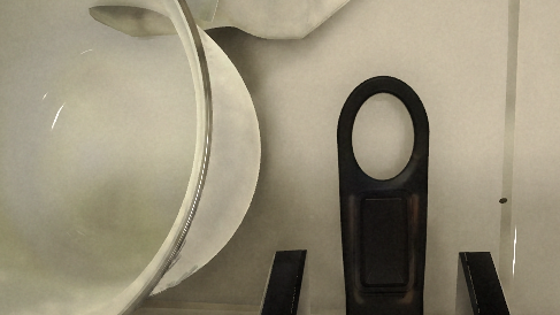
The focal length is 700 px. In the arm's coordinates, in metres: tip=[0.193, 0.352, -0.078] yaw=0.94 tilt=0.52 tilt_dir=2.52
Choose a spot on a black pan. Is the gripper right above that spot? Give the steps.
Black pan: at (383, 262)
Where the gripper would land: (381, 276)
Error right in the picture ≈ 0.000 m
Error up in the picture ≈ 0.003 m
Picture right, in the arm's axes = (cos(yaw), sin(yaw)) = (cos(0.94), sin(0.94)) = (0.590, 0.808)
Picture up, in the arm's axes = (-sin(yaw), cos(yaw)) = (-0.808, 0.590)
Move = error right × picture right + error up × picture up = 0.000 × (0.590, 0.808) + 0.003 × (-0.808, 0.590) = (-0.002, 0.002) m
New position = tip + move = (0.193, 0.352) + (-0.002, 0.002) = (0.191, 0.354) m
Distance to move = √((-0.002)² + 0.002²) = 0.003 m
Lined up (within 0.02 m)? 0.003 < 0.02, so yes
